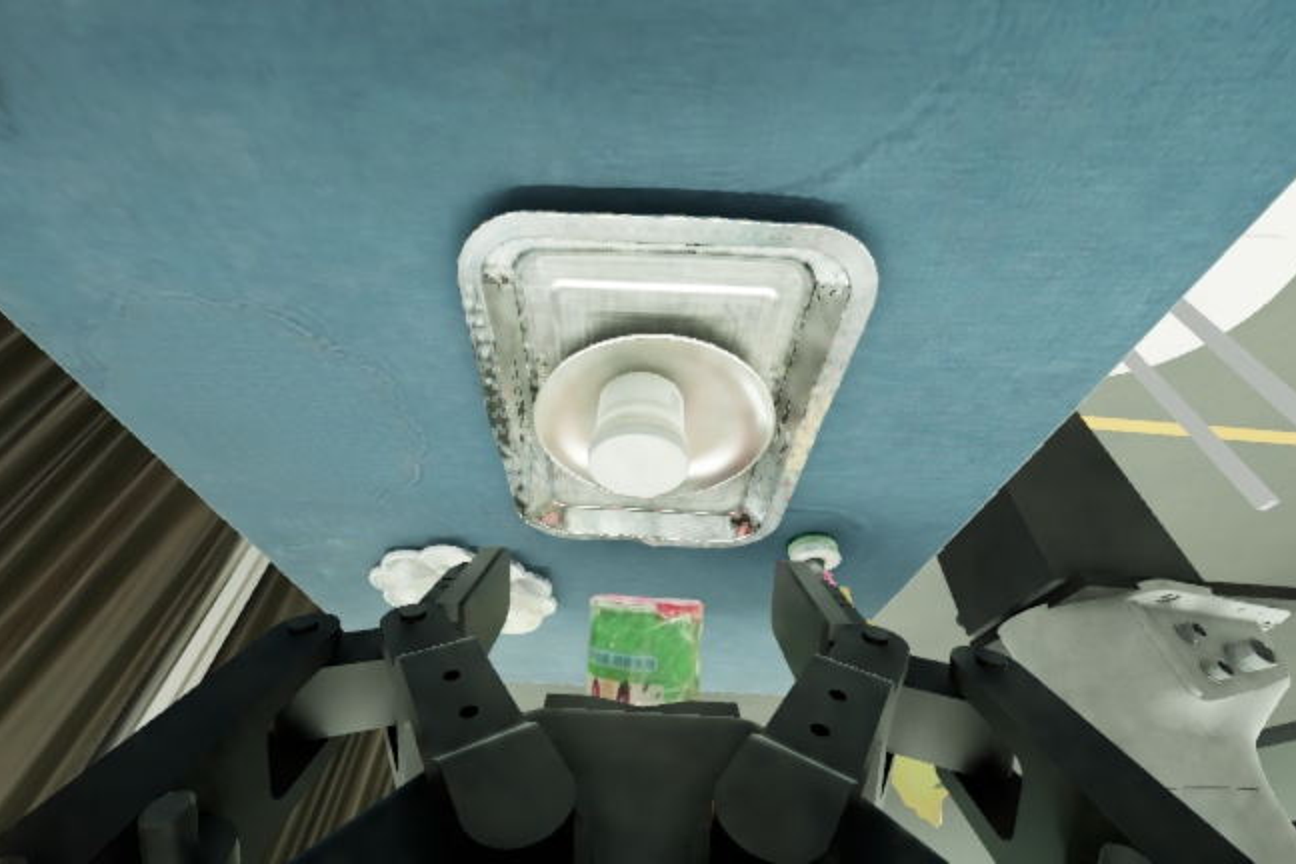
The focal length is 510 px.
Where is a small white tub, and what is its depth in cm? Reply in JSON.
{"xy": [645, 391], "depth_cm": 26.8}
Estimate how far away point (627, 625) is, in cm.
28.9
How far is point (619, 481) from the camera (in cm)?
27.3
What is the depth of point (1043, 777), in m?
0.072
